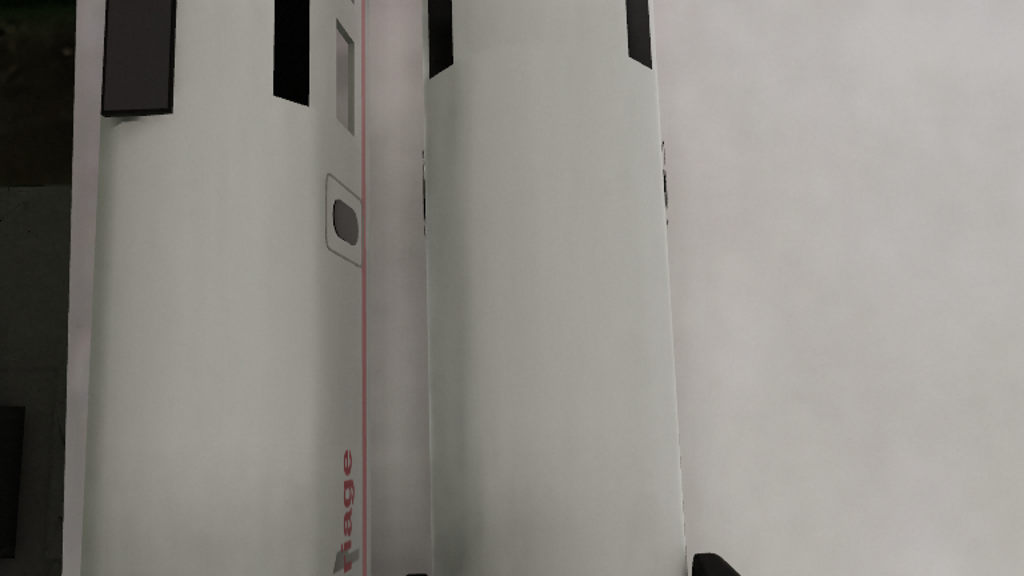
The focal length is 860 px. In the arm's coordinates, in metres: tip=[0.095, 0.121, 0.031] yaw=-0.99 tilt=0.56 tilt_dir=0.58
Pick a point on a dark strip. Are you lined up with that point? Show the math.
Dark strip: pixel (143, 62)
Where the gripper would land: (555, 567)
Offset right in the picture: about -0.052 m
Offset up in the picture: about 0.070 m
Picture right, in the arm's axes = (cos(yaw), sin(yaw)) = (cos(-0.99), sin(-0.99)) = (0.549, -0.836)
Picture up, in the arm's axes = (-sin(yaw), cos(yaw)) = (0.836, 0.549)
Move = offset right * picture right + offset up * picture up = -0.052 * (0.549, -0.836) + 0.070 * (0.836, 0.549) = (0.030, 0.082) m
Goal = tip + move = (0.095, 0.121) + (0.030, 0.082) = (0.125, 0.203) m
Distance to move = sqrt(0.030^2 + 0.082^2) = 0.087 m
Lined up (within 0.02 m)? 0.087 >= 0.02, so no
